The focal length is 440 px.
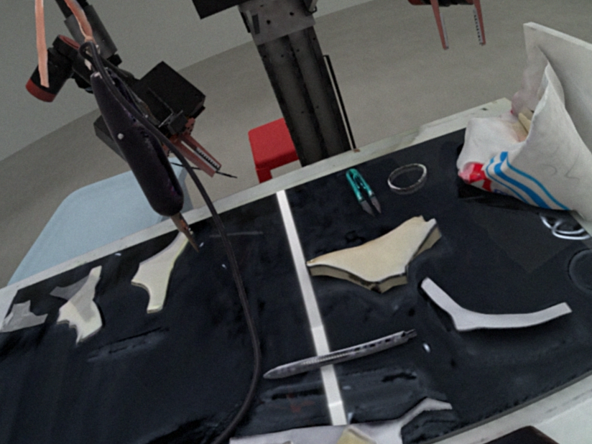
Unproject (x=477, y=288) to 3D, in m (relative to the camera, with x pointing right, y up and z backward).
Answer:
(0.173, -0.061, -0.391)

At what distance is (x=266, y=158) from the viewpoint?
4.855 ft

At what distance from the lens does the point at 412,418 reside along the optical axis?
30.9cm

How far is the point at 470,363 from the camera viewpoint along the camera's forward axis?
334mm

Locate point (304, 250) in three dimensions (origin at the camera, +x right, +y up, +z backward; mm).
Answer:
(10, -33, -511)

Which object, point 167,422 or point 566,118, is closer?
point 167,422

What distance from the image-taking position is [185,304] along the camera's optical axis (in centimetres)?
49.7

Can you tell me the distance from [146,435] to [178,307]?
168 millimetres

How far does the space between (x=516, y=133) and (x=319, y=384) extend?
416mm

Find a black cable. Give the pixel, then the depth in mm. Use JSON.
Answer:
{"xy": [226, 242], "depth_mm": 431}

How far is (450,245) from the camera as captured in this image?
0.445 meters

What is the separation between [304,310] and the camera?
1.438 feet

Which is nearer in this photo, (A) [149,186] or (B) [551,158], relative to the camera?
(B) [551,158]

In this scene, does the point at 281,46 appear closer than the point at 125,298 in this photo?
No

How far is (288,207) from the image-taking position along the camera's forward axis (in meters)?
0.590

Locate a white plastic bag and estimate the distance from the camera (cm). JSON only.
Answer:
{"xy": [542, 159], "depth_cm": 39.8}

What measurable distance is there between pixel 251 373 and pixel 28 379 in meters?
0.316

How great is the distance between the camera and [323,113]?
1095 millimetres

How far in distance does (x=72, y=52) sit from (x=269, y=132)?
1.111 metres
